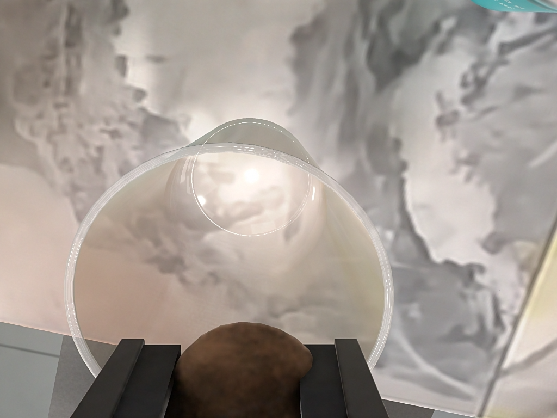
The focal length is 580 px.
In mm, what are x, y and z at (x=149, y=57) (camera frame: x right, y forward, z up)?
(-57, 260, 67)

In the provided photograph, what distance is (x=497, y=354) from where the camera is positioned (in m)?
0.306

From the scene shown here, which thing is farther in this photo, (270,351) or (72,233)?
(72,233)

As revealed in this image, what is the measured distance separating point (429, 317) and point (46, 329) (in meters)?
0.197

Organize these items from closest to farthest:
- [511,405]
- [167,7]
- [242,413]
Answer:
1. [242,413]
2. [167,7]
3. [511,405]

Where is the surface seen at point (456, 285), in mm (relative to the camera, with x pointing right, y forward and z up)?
(90, 294, -38)

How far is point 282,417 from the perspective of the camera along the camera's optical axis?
103mm

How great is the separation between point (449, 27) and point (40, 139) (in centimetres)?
19.2

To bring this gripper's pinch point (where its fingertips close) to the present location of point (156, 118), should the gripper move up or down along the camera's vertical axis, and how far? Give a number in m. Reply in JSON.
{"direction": "up", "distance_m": 0.079}

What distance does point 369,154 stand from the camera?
0.896 feet

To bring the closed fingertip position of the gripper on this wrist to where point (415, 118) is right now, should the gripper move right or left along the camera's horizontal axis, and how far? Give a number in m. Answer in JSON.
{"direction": "right", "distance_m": 0.071}

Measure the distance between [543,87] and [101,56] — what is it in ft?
0.653

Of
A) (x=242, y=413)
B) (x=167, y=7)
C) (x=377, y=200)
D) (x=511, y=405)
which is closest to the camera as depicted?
(x=242, y=413)

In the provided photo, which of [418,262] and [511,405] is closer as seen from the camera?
[418,262]

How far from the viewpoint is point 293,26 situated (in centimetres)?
25.6

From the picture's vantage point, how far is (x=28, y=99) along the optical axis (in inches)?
10.44

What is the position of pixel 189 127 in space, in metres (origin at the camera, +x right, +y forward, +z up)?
(-0.041, 0.269, 0.038)

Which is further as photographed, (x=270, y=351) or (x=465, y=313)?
(x=465, y=313)

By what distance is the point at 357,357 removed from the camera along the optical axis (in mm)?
112

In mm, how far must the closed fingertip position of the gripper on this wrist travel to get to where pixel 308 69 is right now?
175

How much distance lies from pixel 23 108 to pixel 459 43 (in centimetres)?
19.9

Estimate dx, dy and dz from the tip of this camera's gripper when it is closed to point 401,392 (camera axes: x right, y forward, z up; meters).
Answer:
(0.074, 0.192, -0.060)

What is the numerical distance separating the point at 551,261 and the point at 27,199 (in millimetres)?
258

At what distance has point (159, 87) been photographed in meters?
0.264

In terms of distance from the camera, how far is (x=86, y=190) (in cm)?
27.8

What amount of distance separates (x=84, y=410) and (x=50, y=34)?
0.675 feet

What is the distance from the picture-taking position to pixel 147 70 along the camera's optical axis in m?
0.261
